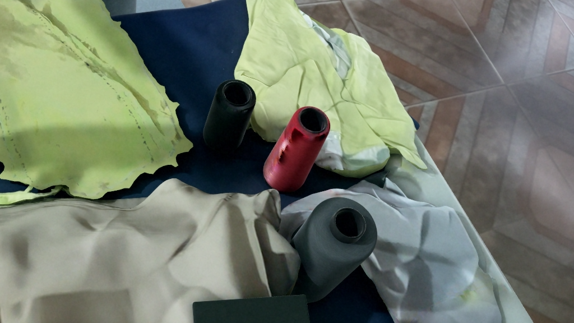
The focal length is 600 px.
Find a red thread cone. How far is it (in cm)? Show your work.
Pixel: (303, 145)
Edge pixels: (278, 140), (315, 159)
Size in the image = sqrt((315 - 278)^2 + (159 - 140)^2) = 42 px
Actual size: about 5.0 cm
Distance = focal length * actual size / size in the image = 600 * 5.0 / 42 = 71.4 cm
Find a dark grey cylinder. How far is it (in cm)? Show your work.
Pixel: (354, 235)
Edge pixels: (302, 226), (349, 273)
Size in the image = sqrt((349 - 302)^2 + (273 - 226)^2) = 66 px
Actual size: about 6.9 cm
Distance = focal length * actual size / size in the image = 600 * 6.9 / 66 = 62.7 cm
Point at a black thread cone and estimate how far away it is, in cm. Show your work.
Pixel: (225, 109)
Edge pixels: (209, 110), (248, 123)
Size in the image = sqrt((248 - 209)^2 + (123 - 110)^2) = 41 px
Actual size: about 4.8 cm
Distance = focal length * actual size / size in the image = 600 * 4.8 / 41 = 70.2 cm
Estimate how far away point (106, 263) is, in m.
0.583
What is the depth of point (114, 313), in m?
0.579
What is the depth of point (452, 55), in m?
2.099
